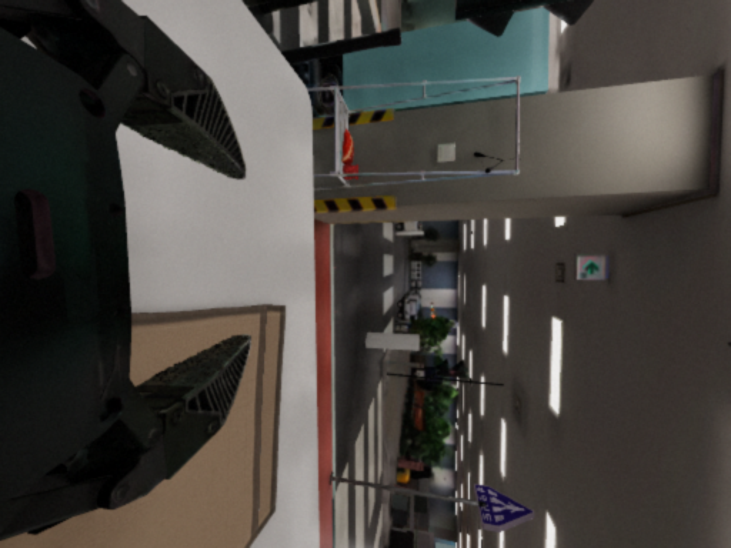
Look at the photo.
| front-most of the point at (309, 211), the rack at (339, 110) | the point at (309, 211) |
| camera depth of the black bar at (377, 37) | 1.576 metres |
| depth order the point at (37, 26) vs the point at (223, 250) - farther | the point at (223, 250) |
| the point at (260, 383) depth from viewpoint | 0.410 metres |
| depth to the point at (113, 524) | 0.221 metres |
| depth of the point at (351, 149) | 1.947 metres |
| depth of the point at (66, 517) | 0.071 metres |
